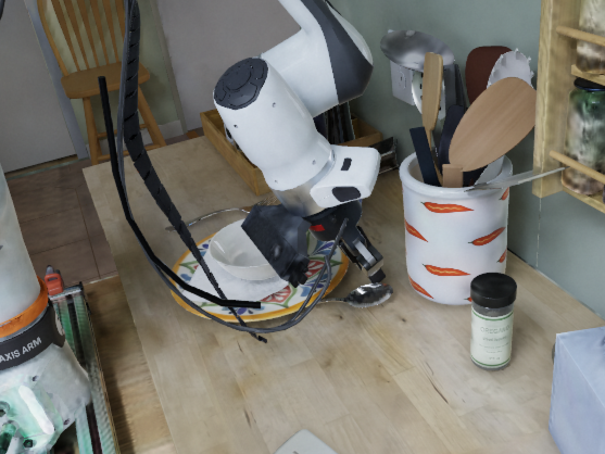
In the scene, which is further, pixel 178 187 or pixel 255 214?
pixel 178 187

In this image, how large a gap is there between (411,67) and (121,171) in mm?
415

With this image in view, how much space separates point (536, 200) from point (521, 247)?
9.1 cm

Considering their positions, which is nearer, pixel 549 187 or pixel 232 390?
pixel 549 187

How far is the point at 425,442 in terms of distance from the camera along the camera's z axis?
707 millimetres

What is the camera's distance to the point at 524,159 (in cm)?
90.6

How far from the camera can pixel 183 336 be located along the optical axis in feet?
3.027

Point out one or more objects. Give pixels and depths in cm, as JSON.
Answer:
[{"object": "silver spoon", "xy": [375, 293], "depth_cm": 93.5}, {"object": "wooden spoon", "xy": [484, 125], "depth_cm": 77.0}]

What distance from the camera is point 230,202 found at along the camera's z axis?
1.247 metres

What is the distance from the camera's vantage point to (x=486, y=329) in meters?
0.754

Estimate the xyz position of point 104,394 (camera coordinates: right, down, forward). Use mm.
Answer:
(-253, 215, 871)

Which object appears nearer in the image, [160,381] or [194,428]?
[194,428]

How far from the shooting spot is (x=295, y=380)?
0.817 m

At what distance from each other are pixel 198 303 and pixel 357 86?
37.4 cm

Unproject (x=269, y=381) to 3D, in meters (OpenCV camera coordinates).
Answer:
(-0.039, 0.188, 0.821)

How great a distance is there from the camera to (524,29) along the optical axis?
83.2 centimetres

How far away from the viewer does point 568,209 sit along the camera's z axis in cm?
84.9

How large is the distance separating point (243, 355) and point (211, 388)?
0.214 ft
